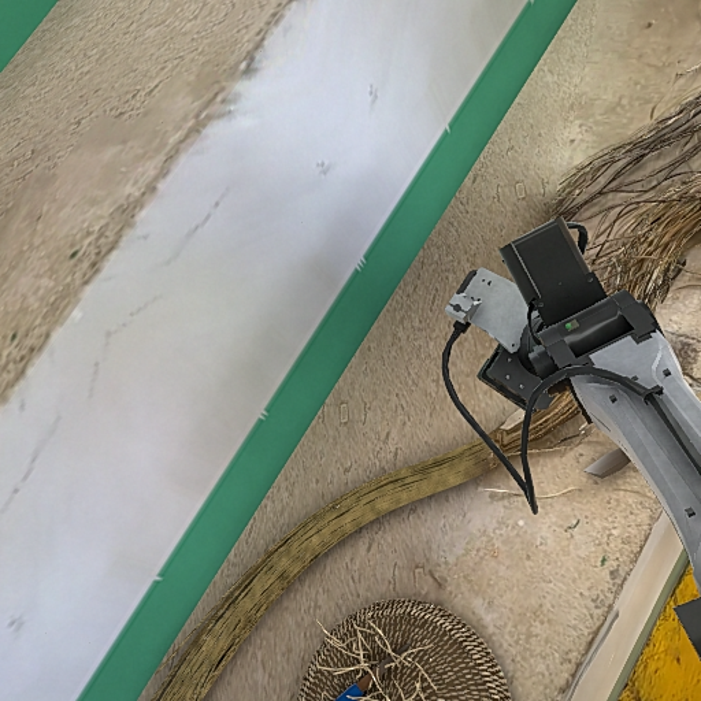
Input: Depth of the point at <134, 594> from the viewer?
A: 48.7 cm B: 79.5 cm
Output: B
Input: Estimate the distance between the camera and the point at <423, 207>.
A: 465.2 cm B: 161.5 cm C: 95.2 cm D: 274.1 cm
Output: C
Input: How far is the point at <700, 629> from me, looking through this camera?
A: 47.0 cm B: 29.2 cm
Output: B
